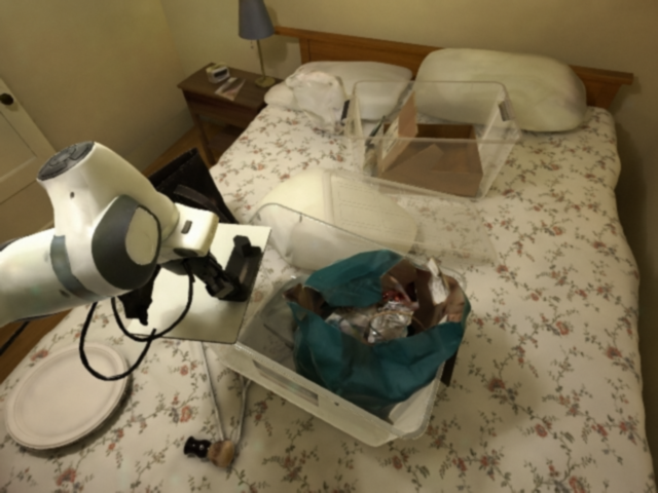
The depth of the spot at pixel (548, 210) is 1.206 m.
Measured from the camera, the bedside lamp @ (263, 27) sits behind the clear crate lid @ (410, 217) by 0.807 m.
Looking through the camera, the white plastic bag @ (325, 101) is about 1.401 m away.
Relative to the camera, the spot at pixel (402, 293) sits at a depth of 0.732 m.
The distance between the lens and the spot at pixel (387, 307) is 0.724 m.
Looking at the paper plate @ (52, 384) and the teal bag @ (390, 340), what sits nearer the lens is the teal bag.
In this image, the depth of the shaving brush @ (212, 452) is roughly 0.779 m.
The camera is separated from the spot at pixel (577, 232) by 1.137 m.
